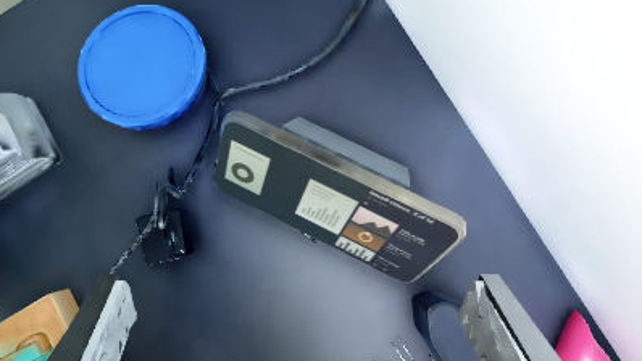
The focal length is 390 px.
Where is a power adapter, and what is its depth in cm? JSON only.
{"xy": [176, 231], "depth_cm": 28.8}
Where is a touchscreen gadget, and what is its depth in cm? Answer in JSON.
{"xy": [300, 182], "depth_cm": 25.2}
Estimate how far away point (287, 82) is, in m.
0.31
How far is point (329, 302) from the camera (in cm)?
29.8
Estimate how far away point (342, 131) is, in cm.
30.7
